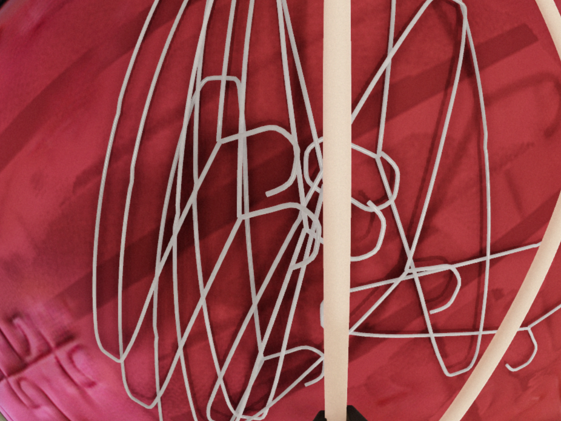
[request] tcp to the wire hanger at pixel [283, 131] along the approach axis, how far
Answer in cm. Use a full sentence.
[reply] Along where the gripper points, the separation between its tips and the wire hanger at pixel [283, 131] is 5.5 centimeters.
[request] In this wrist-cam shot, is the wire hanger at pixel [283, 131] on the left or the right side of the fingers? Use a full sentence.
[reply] Compared with the jaws, the wire hanger at pixel [283, 131] is off to the left.
